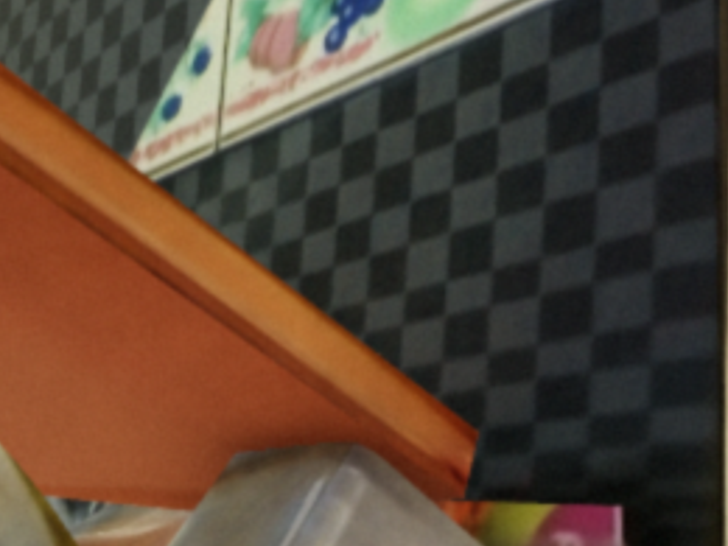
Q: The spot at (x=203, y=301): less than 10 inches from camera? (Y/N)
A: Y
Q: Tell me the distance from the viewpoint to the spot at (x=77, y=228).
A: 8.1 inches
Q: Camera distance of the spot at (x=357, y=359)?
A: 9.4 inches
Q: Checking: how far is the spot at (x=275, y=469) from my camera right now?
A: 9.6 inches
